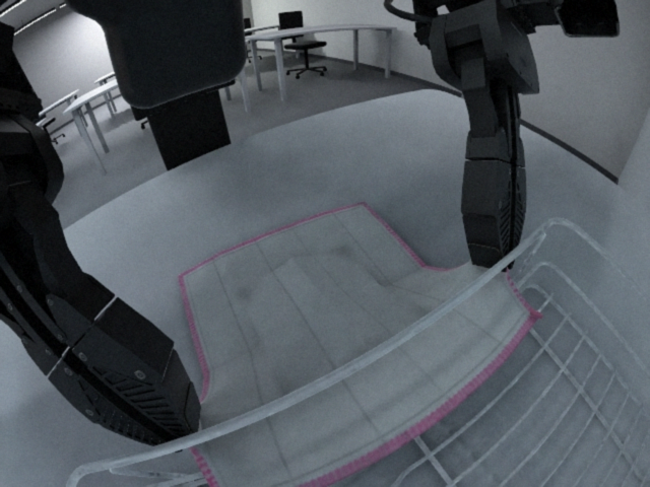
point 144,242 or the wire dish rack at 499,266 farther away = Point 144,242.
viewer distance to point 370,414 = 5.2 in.
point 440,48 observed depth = 5.8 in.
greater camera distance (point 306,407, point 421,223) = Point 421,223.
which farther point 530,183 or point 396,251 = Point 530,183.
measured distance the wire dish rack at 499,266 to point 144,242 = 15.1 in.
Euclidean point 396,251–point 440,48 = 7.5 in.
